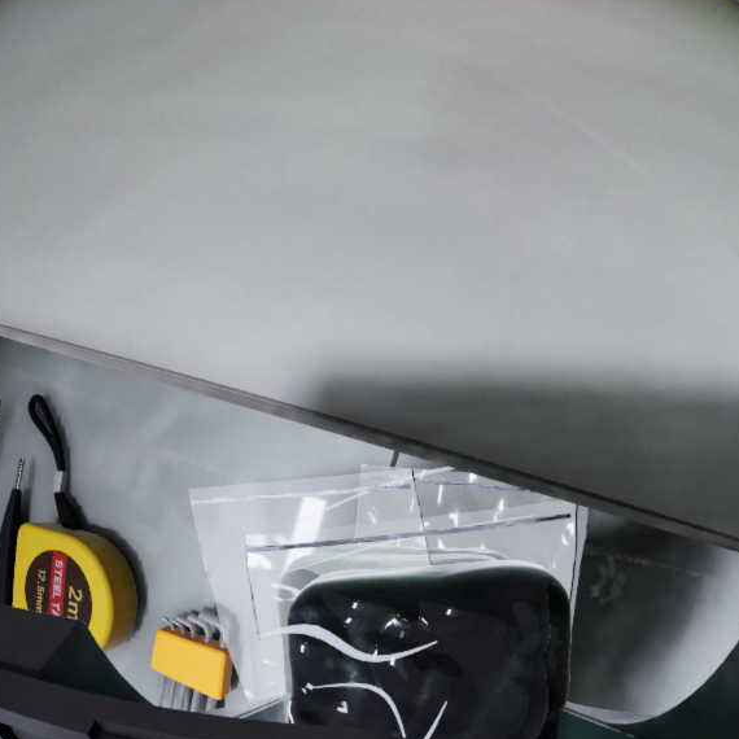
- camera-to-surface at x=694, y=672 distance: 0.157 meters.
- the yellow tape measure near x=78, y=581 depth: 0.172 meters.
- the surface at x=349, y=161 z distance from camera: 0.100 meters.
